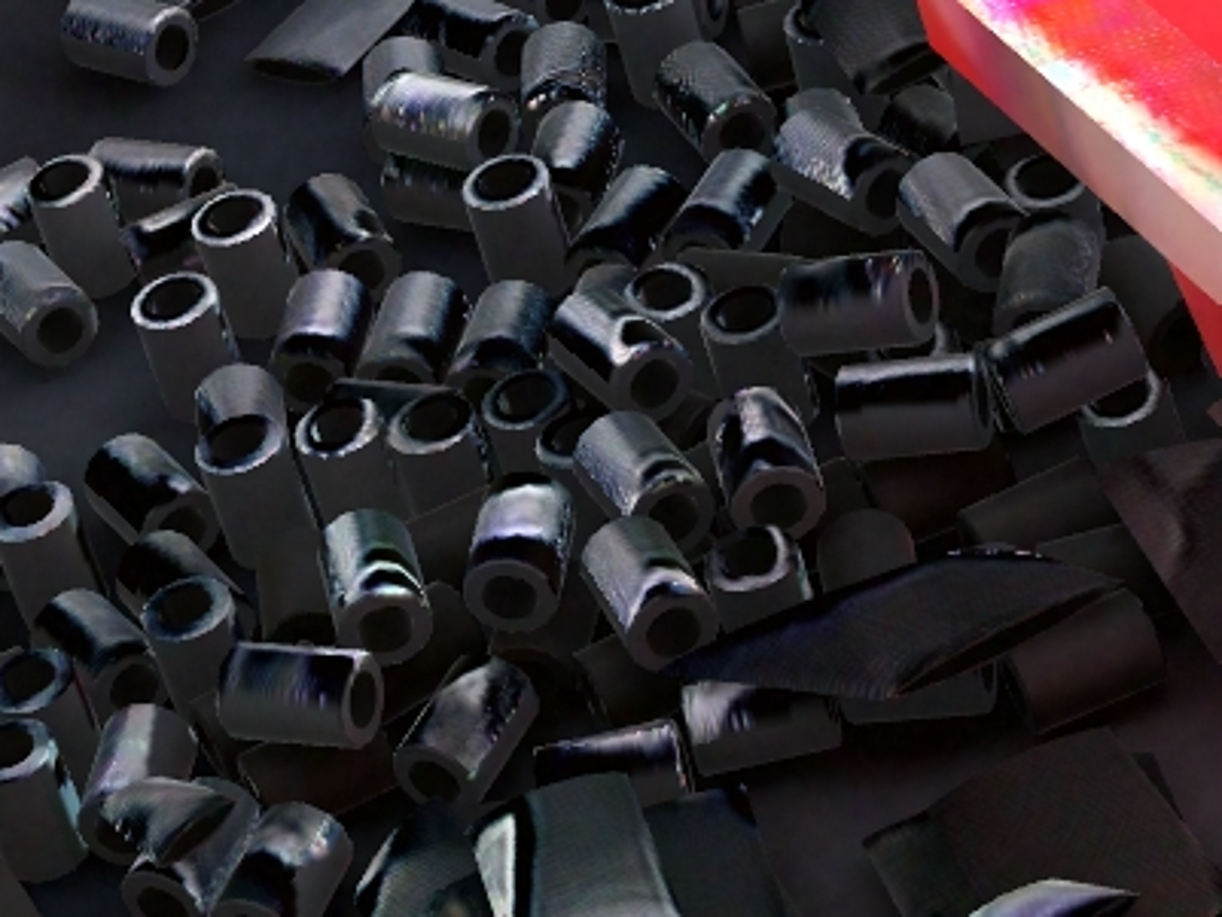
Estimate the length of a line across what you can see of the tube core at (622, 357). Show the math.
Actual size ≈ 2.1 cm
Opposite edges: (559, 307), (679, 403)
Apparent size = √((679 - 559)² + (403 - 307)²) = 154 px
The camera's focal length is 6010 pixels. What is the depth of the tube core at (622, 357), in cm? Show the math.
Distance = focal length × actual size / apparent size = 6010 × 2.1 / 154 = 82.0 cm
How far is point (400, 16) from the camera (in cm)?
93.8
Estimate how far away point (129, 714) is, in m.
0.799
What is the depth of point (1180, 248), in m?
0.587
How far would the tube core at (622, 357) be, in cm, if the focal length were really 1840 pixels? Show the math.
Distance = focal length × actual size / apparent size = 1840 × 2.1 / 154 = 25.1 cm
